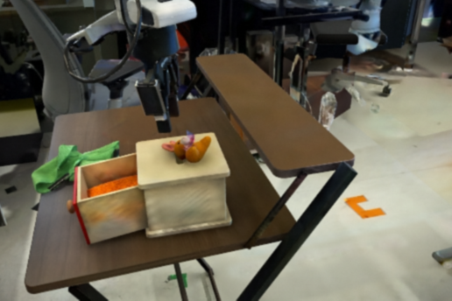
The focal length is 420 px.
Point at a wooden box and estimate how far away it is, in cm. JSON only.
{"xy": [153, 202], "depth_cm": 69.6}
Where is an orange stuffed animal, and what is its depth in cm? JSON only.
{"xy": [180, 150], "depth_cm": 72.4}
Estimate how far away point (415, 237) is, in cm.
172.8
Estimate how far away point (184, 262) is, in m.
1.609
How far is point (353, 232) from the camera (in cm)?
175.8
